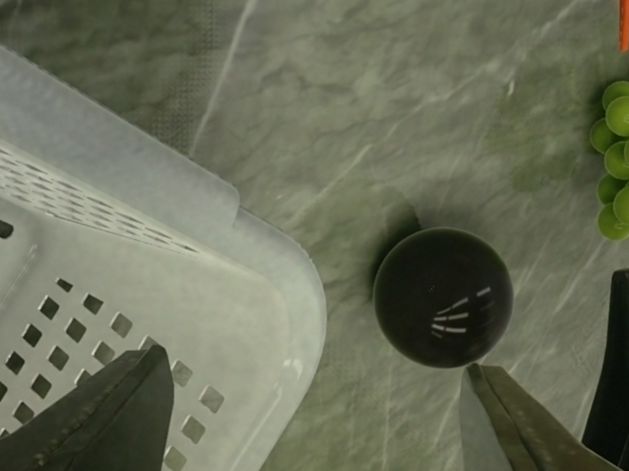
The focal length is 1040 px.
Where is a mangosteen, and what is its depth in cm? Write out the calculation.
Pixel: (430, 280)
Edge pixels: (373, 297), (514, 297)
Size in the image = 514 - 373 = 141 px
Real size ≈ 6.0 cm
Depth = focal length · real size / size in the image = 1040 · 6.0 / 141 = 44.3 cm
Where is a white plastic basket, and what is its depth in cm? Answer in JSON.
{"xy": [193, 307], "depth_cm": 31.4}
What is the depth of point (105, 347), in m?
0.39
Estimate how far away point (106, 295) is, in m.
0.33
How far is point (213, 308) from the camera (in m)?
0.31
